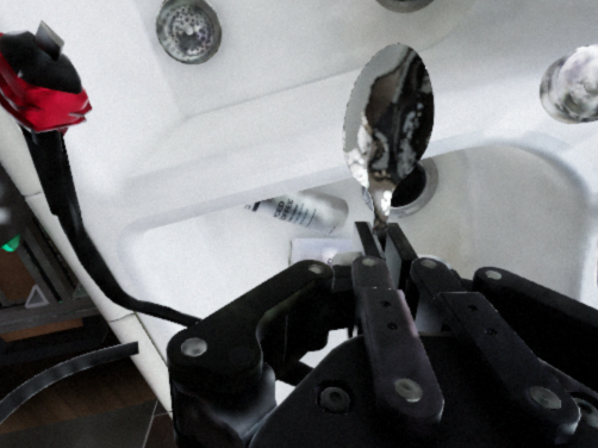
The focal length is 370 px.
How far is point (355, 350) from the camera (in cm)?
8.8
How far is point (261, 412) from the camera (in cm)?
7.7
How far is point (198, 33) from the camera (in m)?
0.474
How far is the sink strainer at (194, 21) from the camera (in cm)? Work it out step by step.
Physical span ≈ 8.1 cm
Edge pixels: (165, 51), (211, 5)
Span in the image = √((211 − 165)² + (51 − 5)²) = 65 px
Distance = focal length × physical span ÷ span in the image = 370 × 8.1 ÷ 65 = 46.1 cm
